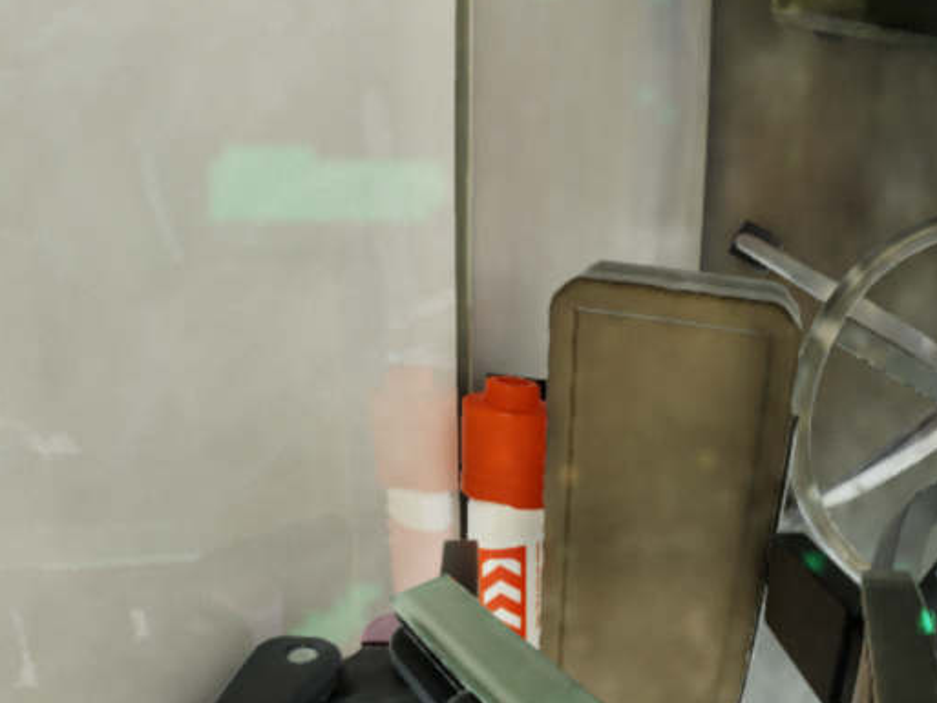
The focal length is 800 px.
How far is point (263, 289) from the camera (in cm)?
10.5
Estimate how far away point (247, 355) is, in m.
0.103
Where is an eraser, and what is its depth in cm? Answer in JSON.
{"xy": [716, 408], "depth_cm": 15.6}
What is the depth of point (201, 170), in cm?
8.8
